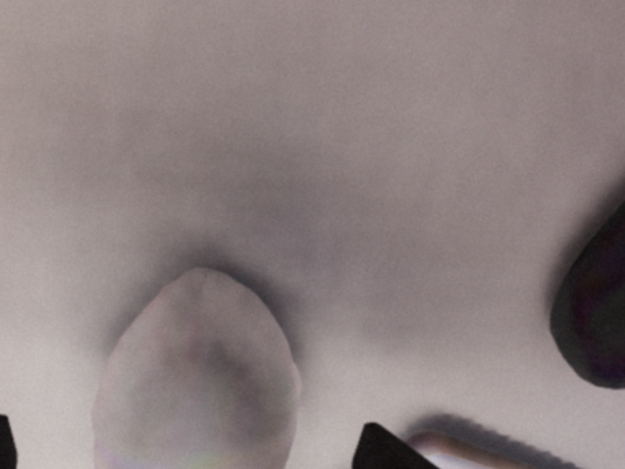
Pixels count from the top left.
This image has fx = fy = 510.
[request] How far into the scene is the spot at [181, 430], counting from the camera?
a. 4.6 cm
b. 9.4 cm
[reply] b.
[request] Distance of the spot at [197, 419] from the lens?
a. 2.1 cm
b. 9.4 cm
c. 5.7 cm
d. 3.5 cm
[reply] b.
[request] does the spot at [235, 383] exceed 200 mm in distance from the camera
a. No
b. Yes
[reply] a.
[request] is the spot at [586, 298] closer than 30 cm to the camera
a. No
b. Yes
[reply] b.
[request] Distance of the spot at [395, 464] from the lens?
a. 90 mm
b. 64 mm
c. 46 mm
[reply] a.
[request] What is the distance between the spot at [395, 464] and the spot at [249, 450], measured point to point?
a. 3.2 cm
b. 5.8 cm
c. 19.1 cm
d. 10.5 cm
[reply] a.
